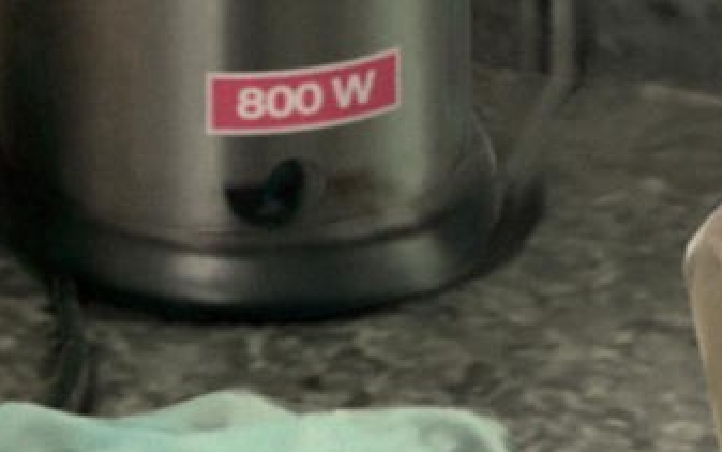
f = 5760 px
Give me the depth of the surface at x=628, y=110. [feet]
5.7 feet

Camera distance of the surface at x=114, y=335, in feet?
5.3 feet

Could you estimate how far the surface at x=243, y=324 is from the camera, in feet?
5.3 feet

depth of the surface at x=215, y=172
[feet]
5.3 feet

Estimate depth: the surface at x=206, y=311. [feet]
5.3 feet

Could you tell me how far apart the surface at x=373, y=298 and the surface at x=628, y=110 really are, in feet?
0.5 feet

Tell me how far into the scene the surface at x=575, y=80 sits, measured from the camera. [feet]
5.8 feet

Can you tell how far the surface at x=373, y=298 is from the camera, in feet?
5.3 feet

